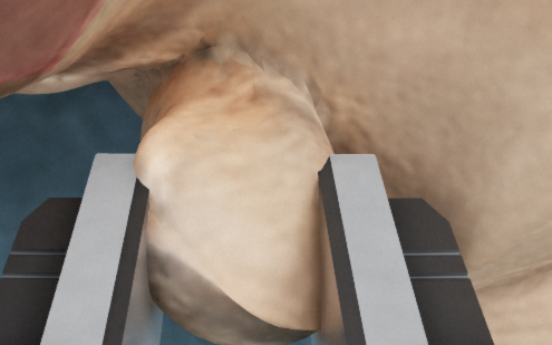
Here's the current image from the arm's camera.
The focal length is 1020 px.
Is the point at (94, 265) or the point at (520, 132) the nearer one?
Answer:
the point at (94, 265)
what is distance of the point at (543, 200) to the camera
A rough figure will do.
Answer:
12 cm
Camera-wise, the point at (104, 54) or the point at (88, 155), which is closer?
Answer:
the point at (104, 54)
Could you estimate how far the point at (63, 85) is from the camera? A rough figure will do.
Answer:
14 cm
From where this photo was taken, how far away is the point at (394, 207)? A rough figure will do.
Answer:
11 cm
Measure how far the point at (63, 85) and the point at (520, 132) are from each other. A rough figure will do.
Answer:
6 cm
